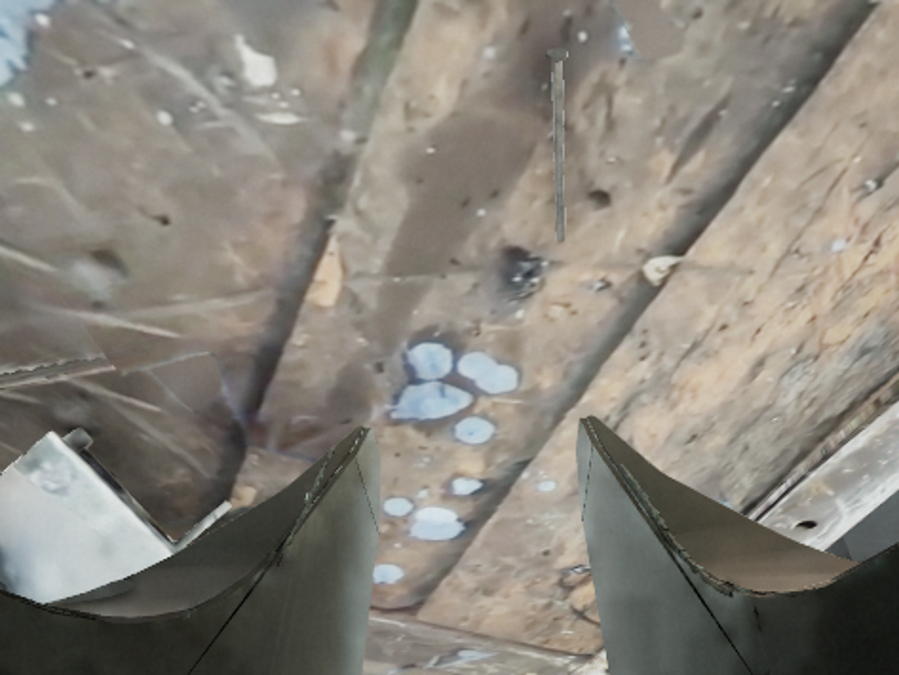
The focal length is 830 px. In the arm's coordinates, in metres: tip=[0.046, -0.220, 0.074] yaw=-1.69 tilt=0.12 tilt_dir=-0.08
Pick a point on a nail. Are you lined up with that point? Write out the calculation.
Nail: at (559, 137)
Where the gripper would land: (472, 235)
Offset right in the image ≈ 0.018 m
Offset up in the image ≈ 0.024 m
Image right, in the arm's axes = (cos(yaw), sin(yaw)) = (cos(-1.69), sin(-1.69)) = (-0.119, -0.993)
Image up, in the arm's axes = (-sin(yaw), cos(yaw)) = (0.993, -0.119)
Move = offset right · image right + offset up · image up = 0.018 · (-0.119, -0.993) + 0.024 · (0.993, -0.119) = (0.022, -0.021) m
Goal = tip + move = (0.046, -0.220) + (0.022, -0.021) = (0.068, -0.241) m
Distance to move = √(0.022² + (-0.021)²) = 0.030 m
Lined up (within 0.02 m)? 0.030 ≥ 0.02, so no
